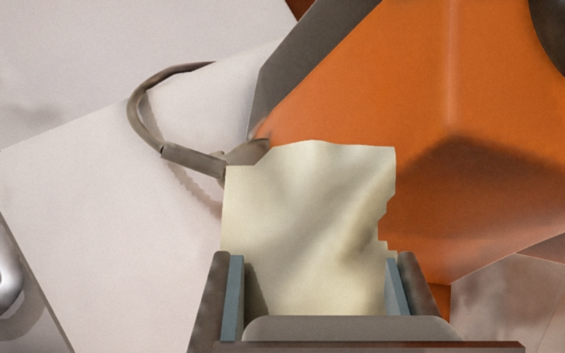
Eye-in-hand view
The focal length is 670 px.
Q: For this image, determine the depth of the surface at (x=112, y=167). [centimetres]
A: About 39.8 centimeters.
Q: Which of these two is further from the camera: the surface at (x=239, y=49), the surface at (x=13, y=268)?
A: The farther one is the surface at (x=239, y=49).
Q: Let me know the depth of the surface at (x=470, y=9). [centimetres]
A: Roughly 22.8 centimeters from the viewpoint.
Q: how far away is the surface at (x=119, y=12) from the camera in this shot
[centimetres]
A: Looks like 65.8 centimeters.
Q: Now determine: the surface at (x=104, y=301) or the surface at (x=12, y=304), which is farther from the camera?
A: The surface at (x=12, y=304).
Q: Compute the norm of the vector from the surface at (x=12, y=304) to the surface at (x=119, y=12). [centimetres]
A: Around 30.0 centimeters.
